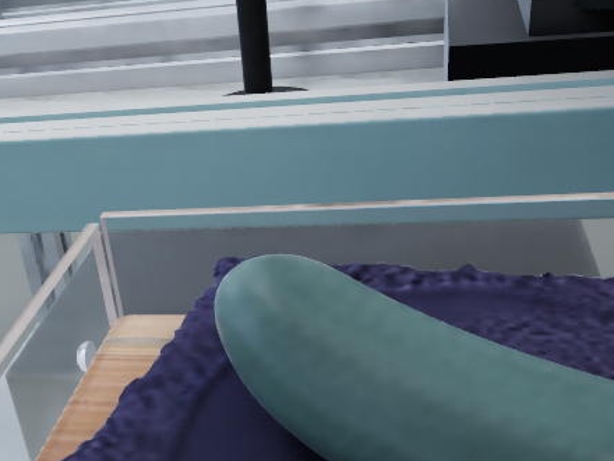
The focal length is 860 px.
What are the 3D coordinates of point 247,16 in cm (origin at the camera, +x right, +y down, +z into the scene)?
(-2.9, -9.7, 41.2)

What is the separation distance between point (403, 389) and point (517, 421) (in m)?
0.01

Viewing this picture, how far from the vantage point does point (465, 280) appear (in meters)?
0.16

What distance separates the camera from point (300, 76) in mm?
513

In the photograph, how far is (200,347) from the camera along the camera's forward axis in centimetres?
14.6

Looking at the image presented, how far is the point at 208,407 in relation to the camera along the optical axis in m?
0.13

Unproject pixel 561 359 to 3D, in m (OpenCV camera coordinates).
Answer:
(0.039, 0.021, 0.140)

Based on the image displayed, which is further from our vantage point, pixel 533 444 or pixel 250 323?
pixel 250 323

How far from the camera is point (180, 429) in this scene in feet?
0.42

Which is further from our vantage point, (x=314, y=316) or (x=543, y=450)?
(x=314, y=316)

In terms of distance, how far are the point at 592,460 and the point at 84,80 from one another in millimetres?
479

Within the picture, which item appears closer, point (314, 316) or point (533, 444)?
point (533, 444)

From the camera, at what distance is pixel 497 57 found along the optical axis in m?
0.34

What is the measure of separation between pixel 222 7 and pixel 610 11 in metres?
0.24

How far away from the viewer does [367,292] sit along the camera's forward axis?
119 millimetres

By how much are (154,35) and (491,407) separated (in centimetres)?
44.6

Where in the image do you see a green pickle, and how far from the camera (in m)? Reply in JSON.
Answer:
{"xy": [402, 425], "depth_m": 0.101}

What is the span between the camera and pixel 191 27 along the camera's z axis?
1.661 ft
